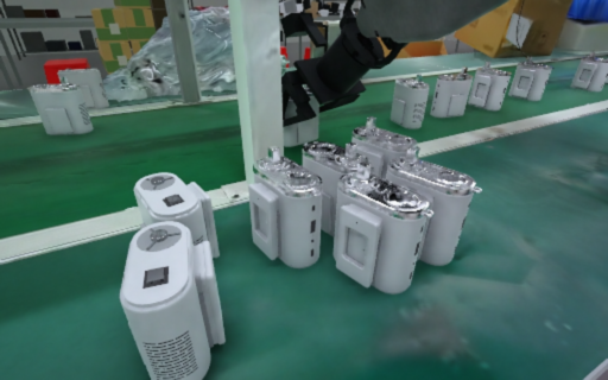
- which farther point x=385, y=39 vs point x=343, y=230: point x=385, y=39
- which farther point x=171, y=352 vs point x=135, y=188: point x=135, y=188
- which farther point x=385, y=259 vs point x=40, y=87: point x=40, y=87
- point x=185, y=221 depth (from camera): 22.8 centimetres
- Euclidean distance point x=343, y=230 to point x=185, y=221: 11.7 centimetres
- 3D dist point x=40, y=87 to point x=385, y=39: 54.5 centimetres
